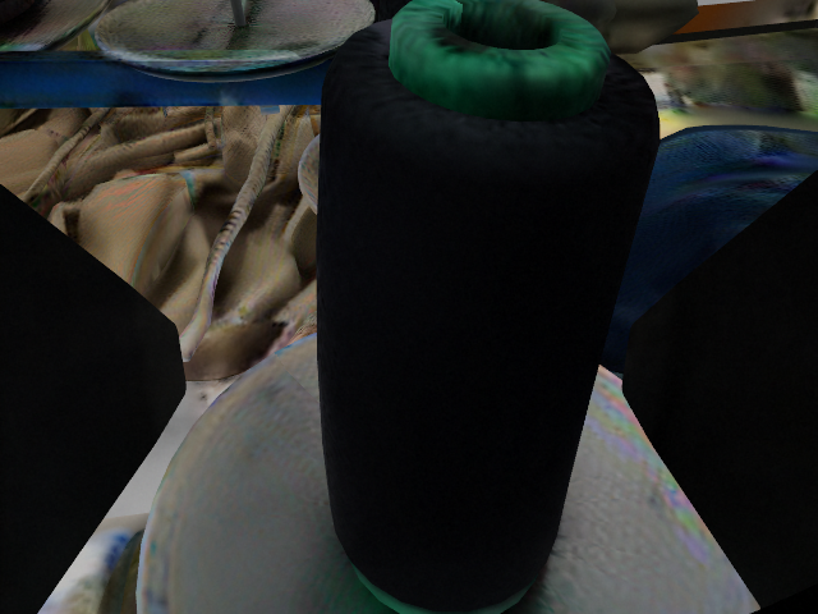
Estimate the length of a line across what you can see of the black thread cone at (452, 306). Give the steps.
Physical size ≈ 3.7 cm
Opposite edges: (317, 301), (613, 312)
Size in the image = √((613 - 317)² + (312 - 301)²) = 296 px
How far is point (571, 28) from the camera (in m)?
0.07
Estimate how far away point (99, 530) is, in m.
0.17
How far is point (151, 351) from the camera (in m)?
0.09
